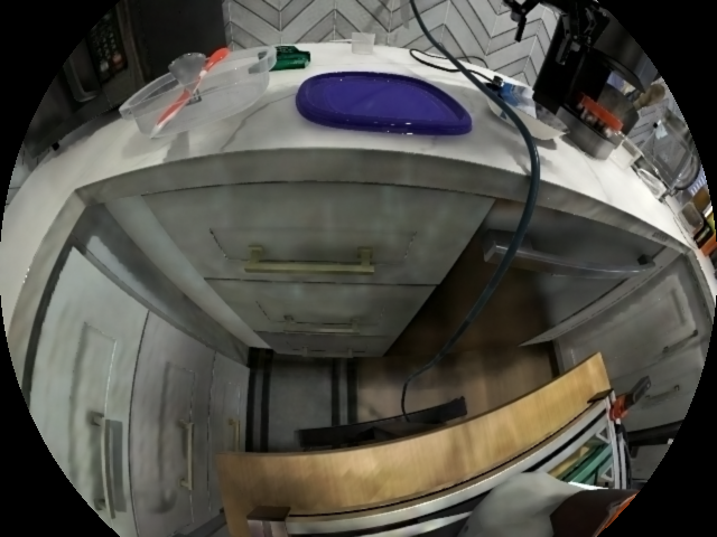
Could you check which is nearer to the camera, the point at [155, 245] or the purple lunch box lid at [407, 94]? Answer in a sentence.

Weighing the point at [155, 245] against the purple lunch box lid at [407, 94] for camera distance, the nearer is the purple lunch box lid at [407, 94].

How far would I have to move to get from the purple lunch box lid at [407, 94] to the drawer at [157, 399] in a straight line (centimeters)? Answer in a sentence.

Measured point to point, the purple lunch box lid at [407, 94] and the drawer at [157, 399] are 59.4 cm apart.

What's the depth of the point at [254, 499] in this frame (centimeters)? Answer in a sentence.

Measured from the camera, the point at [254, 499] is 16.6 cm away.

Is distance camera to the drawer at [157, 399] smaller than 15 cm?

no

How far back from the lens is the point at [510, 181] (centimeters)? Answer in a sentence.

The photo places the point at [510, 181] at a depth of 17.2 cm.

